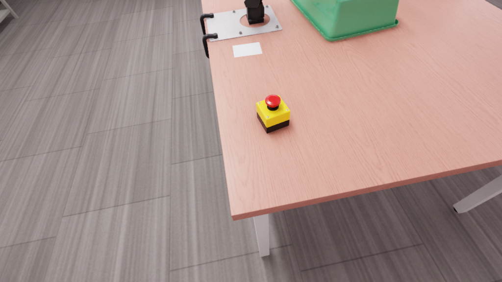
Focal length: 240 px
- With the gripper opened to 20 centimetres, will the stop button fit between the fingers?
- Yes
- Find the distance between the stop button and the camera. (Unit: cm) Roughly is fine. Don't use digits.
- Sixty centimetres
